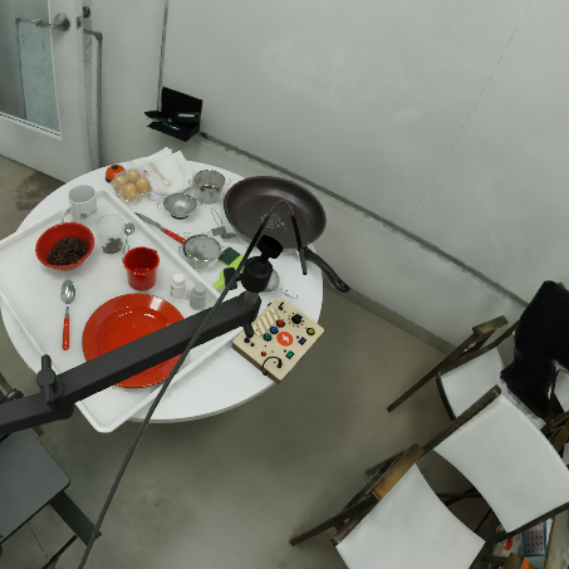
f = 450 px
Query: How far is the red bowl located at (x=70, y=230) from where the picture was taken in m?
Result: 1.12m
Query: Can you tell me whether the white cloth located at (x=171, y=166) or the wooden activity board located at (x=297, y=334) is closer to the camera?
Result: the wooden activity board
Query: Distance of the spot at pixel (x=268, y=406) from the lens in m?
Result: 1.77m
Query: How far into the scene is the spot at pixel (x=245, y=361), counting from the camera in m?
Result: 1.06m
Query: What is the depth value of the spot at pixel (x=234, y=166) in m?
Result: 1.94m
Query: Any idea how far the spot at pixel (x=405, y=155) is from the spot at pixel (x=245, y=361) in m?
Result: 0.99m
Query: From where this photo was taken, how far away is the spot at pixel (x=495, y=401) in m?
Result: 1.15m
